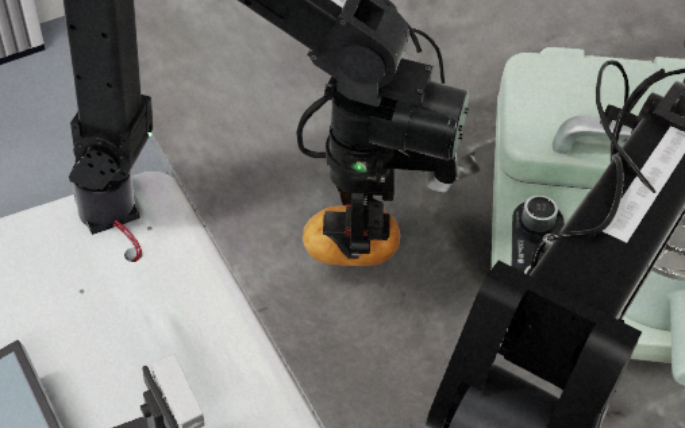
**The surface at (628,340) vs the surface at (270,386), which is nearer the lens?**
the surface at (628,340)

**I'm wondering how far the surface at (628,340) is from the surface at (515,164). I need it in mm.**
600 mm

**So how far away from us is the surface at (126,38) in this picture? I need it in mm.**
1042 mm

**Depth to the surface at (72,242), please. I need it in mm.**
1206 mm

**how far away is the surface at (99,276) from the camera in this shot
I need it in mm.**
1180 mm

